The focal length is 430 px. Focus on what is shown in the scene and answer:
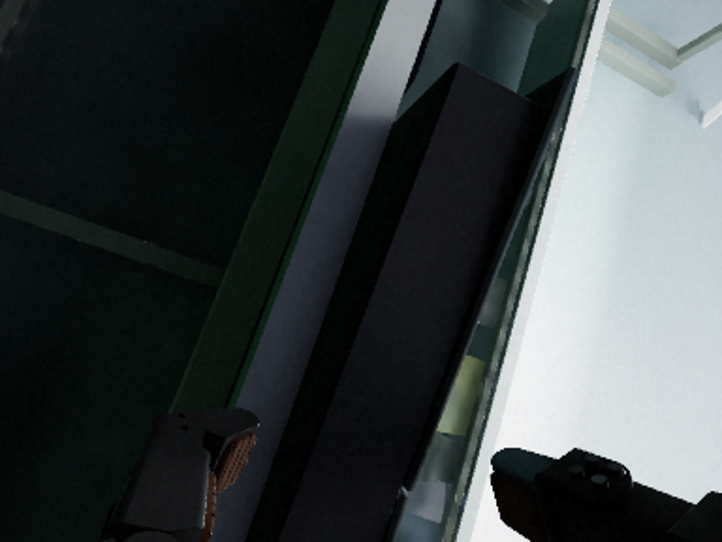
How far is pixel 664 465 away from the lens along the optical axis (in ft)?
3.497

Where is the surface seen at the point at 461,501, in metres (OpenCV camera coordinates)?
(0.161, 0.367, 0.678)

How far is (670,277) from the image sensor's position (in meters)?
1.125

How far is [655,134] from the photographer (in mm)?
1156

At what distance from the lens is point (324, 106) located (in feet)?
1.105

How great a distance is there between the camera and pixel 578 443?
1.007m

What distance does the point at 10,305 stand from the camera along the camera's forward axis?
0.746m

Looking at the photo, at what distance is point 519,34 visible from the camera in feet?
3.506

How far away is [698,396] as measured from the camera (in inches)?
43.86

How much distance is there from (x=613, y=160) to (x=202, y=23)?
1.037 meters

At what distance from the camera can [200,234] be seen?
83.4cm

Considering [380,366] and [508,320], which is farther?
[508,320]

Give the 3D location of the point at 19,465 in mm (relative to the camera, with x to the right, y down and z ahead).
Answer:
(-569, 325, 729)

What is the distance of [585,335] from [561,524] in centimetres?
104.6

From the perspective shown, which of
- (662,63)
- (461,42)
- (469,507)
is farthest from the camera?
(662,63)

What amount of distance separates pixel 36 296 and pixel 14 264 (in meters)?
0.066

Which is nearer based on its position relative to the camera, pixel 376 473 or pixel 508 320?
pixel 376 473

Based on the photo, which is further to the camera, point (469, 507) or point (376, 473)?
point (469, 507)

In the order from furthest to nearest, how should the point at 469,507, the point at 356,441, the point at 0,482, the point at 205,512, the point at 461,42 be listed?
the point at 461,42 → the point at 0,482 → the point at 469,507 → the point at 356,441 → the point at 205,512

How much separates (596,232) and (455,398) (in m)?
0.649

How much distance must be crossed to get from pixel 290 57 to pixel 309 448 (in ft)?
3.027

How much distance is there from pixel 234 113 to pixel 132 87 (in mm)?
187

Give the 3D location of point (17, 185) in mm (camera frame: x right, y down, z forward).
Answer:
(-600, -150, 765)
